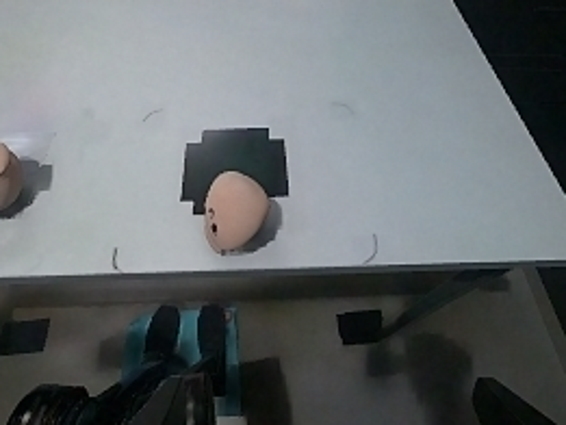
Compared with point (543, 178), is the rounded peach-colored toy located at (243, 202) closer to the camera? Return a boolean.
True
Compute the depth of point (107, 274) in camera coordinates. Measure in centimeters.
40.5 cm
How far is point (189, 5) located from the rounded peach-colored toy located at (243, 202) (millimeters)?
562 mm
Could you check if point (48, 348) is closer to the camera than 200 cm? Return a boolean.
True
